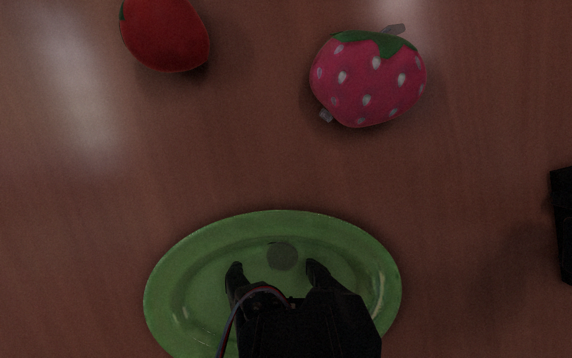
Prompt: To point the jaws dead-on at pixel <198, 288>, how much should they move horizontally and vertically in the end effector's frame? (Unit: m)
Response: 0.082 m to the left, 0.031 m down

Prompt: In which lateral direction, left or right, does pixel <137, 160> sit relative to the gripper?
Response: left

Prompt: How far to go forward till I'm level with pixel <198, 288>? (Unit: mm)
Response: 12 mm

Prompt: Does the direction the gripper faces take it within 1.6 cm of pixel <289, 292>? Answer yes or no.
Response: no

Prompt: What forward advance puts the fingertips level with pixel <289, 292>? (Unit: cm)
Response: 0.8 cm

